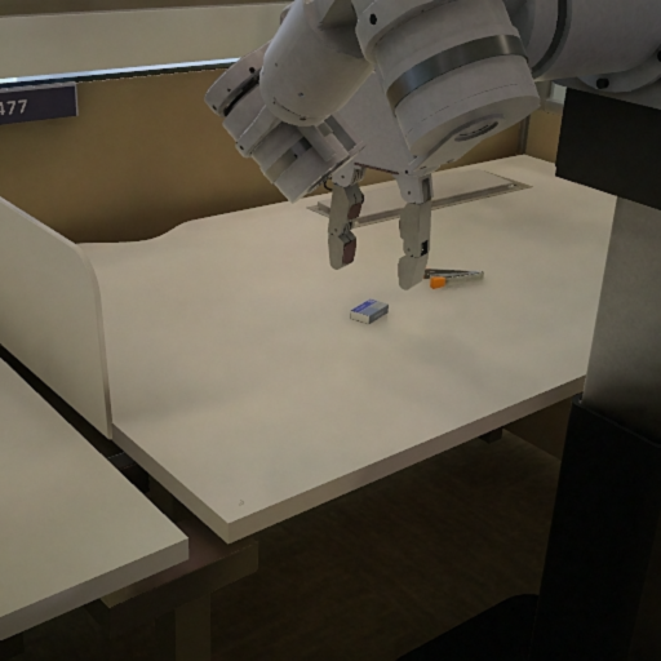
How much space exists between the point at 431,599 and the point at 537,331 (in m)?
0.813

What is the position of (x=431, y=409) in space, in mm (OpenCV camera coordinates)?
(123, 96, 1201)

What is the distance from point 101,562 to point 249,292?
2.167ft

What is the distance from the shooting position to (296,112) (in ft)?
3.133

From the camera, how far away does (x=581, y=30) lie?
77.2cm

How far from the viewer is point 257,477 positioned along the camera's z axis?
105.2 centimetres

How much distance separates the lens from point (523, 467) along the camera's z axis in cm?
248.8

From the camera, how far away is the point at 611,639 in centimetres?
121.5

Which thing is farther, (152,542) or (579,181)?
(579,181)

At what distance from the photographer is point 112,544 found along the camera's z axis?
3.075 ft

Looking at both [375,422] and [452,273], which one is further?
[452,273]

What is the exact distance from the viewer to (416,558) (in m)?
2.139

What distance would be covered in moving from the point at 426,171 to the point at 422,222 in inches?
3.01

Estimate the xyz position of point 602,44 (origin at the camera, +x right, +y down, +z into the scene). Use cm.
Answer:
(21.9, -23.1, 79.9)

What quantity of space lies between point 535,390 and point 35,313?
2.076 ft

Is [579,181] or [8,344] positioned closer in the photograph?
[579,181]

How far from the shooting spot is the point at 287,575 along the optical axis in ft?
6.788

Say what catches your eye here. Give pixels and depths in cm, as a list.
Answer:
- silver stapler [452, 276]: 156.3 cm
- blue staple box [373, 309]: 143.5 cm
- white desk divider [36, 293]: 119.9 cm
